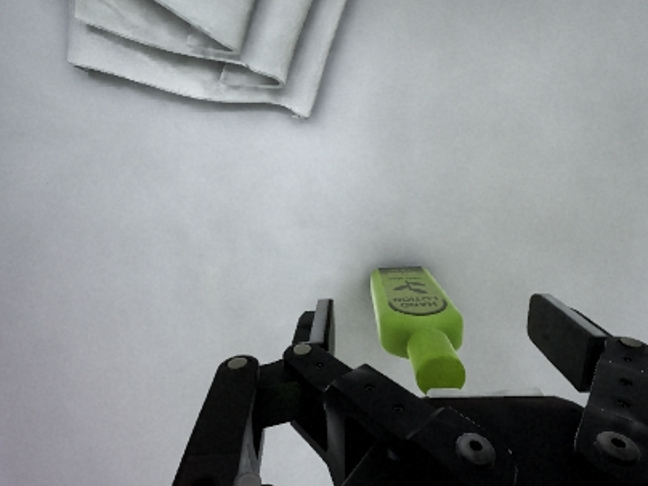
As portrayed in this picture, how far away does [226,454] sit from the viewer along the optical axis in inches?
2.88

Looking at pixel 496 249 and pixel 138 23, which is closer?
pixel 138 23

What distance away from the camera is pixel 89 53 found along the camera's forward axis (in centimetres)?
21.3

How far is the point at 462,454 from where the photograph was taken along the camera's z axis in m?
0.059

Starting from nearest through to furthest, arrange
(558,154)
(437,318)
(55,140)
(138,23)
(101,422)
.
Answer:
(437,318) → (138,23) → (558,154) → (55,140) → (101,422)

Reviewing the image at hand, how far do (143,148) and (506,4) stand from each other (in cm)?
24.6

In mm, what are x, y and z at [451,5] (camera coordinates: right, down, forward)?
(78, -144, 202)

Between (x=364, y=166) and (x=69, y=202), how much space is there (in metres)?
0.205

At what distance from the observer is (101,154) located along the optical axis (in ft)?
0.793

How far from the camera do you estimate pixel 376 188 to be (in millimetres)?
232

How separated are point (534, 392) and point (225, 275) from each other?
0.211 metres

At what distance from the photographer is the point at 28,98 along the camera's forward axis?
0.776ft

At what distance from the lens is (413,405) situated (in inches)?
3.00

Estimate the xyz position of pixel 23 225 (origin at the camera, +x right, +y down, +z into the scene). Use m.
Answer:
(-0.209, -0.012, 0.258)

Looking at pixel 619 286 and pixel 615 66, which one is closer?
pixel 615 66

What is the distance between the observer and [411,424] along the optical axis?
0.071 m

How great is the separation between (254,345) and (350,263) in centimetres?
9.8

